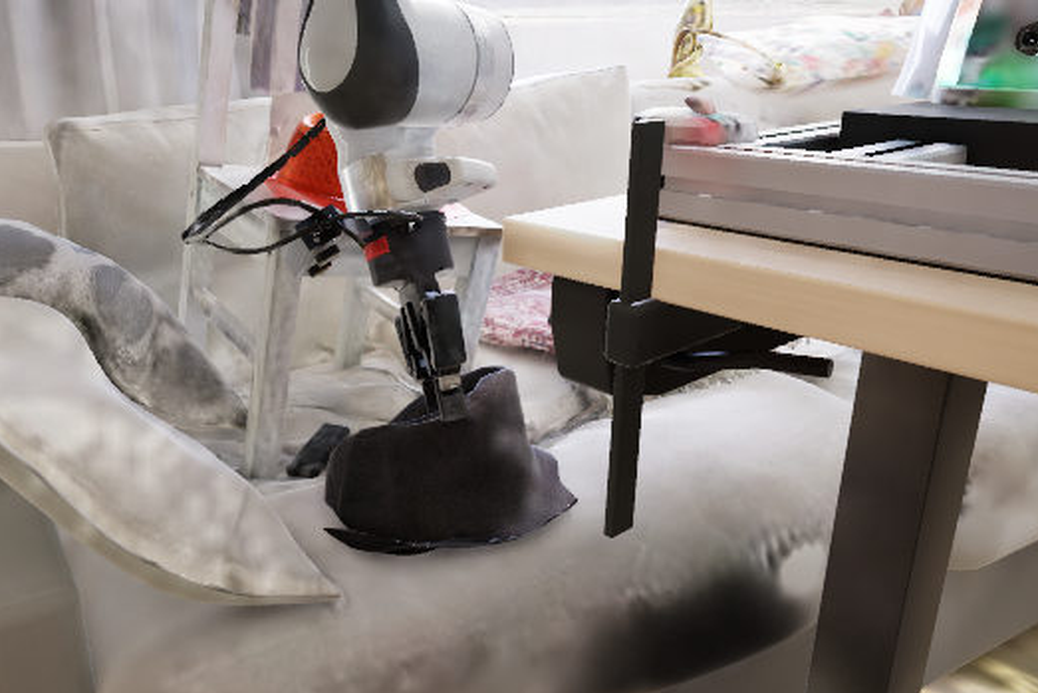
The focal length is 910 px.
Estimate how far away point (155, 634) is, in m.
0.689
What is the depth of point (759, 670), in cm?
100.3
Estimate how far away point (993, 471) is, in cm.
105.1
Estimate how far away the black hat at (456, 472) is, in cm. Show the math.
Actual size ≈ 20.8 cm
Edges: (329, 535), (529, 437)
Apparent size = √((529 - 329)² + (535 - 437)²) = 223 px
Depth = focal length · actual size / apparent size = 910 · 20.8 / 223 = 84.9 cm
